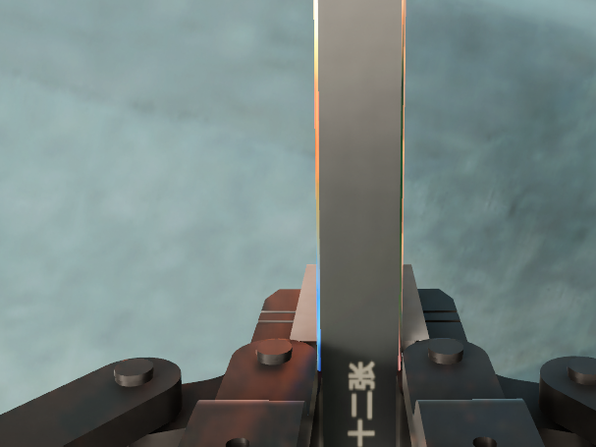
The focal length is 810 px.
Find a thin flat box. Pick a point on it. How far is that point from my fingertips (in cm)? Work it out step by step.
Where the fingertips would meet: pixel (359, 327), depth ~ 15.2 cm
Thin flat box: pixel (358, 231), depth ~ 11.6 cm
Ahead = object depth - fingertip depth = 11.6 - 15.2 = -3.6 cm
Right of the fingertips ~ 0.0 cm
Down from the fingertips ~ -2.2 cm
Distance = sqrt(ahead**2 + right**2 + down**2) = sqrt((-3.6)**2 + 0.0**2 + (-2.2)**2) = 4.2 cm
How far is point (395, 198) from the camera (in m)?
0.12
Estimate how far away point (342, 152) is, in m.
0.11
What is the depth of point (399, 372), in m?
0.12
